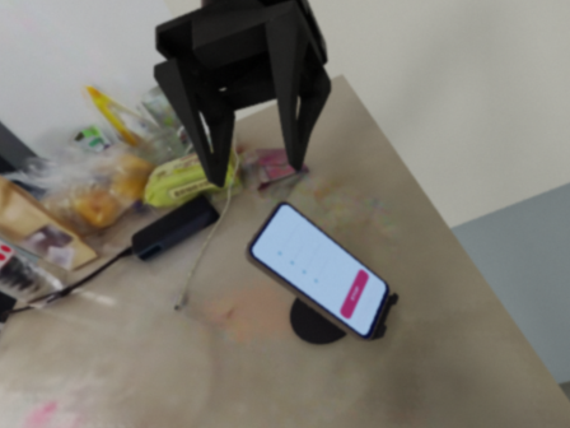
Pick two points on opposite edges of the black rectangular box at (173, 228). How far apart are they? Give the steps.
True size ≈ 19.9 cm
Endpoints: (123, 258), (212, 205)
Apparent size = √((212 − 123)² + (258 − 205)²) = 104 px
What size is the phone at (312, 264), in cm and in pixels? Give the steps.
True size ≈ 16.8 cm
Endpoints: (259, 225), (381, 314)
Apparent size = √((381 − 259)² + (314 − 225)²) = 151 px
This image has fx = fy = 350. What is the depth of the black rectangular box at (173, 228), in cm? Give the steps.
Depth = focal length × true size / apparent size = 350 × 19.9 / 104 = 67.0 cm
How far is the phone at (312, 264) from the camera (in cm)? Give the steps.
Depth = focal length × true size / apparent size = 350 × 16.8 / 151 = 38.9 cm
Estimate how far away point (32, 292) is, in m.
0.642
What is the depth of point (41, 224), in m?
0.643
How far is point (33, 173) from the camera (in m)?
0.821
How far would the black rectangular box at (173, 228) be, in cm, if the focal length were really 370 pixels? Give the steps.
Depth = focal length × true size / apparent size = 370 × 19.9 / 104 = 70.8 cm
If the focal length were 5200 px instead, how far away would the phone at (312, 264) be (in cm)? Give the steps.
Depth = focal length × true size / apparent size = 5200 × 16.8 / 151 = 578.5 cm
